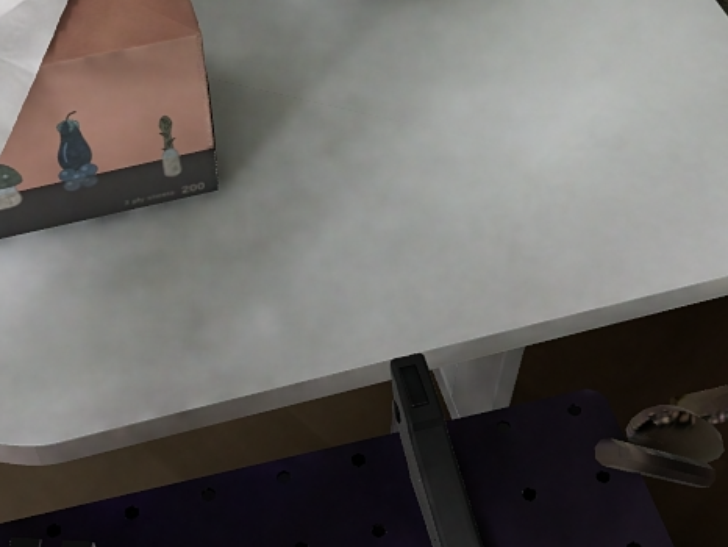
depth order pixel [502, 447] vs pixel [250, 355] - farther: pixel [250, 355]
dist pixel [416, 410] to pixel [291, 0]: 39.9 cm
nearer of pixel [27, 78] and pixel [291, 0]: pixel [27, 78]
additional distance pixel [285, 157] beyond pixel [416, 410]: 23.9 cm
